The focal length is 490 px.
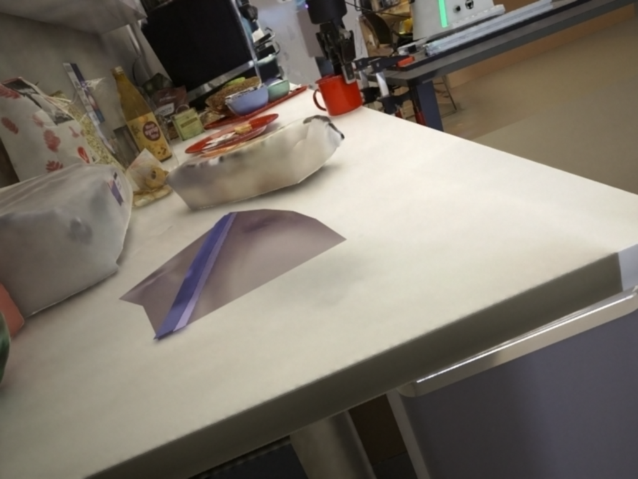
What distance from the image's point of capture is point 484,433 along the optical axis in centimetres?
52.0

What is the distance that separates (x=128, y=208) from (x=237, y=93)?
101.1 cm

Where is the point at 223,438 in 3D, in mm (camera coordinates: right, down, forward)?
(-56, 116, 288)

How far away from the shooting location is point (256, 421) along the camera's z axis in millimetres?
288

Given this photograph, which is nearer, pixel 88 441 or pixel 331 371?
pixel 331 371

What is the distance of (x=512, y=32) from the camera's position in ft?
3.634

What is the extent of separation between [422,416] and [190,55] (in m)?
1.981

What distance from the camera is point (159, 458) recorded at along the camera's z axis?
0.933 ft

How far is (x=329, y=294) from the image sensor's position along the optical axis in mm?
371

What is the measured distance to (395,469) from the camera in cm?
123.4

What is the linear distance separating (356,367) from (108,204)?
0.479 m

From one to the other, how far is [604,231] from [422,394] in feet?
0.801

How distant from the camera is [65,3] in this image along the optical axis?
4.099ft

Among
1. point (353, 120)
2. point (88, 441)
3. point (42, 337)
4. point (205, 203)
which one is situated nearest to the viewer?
point (88, 441)

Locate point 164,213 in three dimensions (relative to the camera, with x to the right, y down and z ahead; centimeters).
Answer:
(-25.3, -4.2, 80.8)

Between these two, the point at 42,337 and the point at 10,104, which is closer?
the point at 42,337

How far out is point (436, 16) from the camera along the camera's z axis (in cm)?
117.4
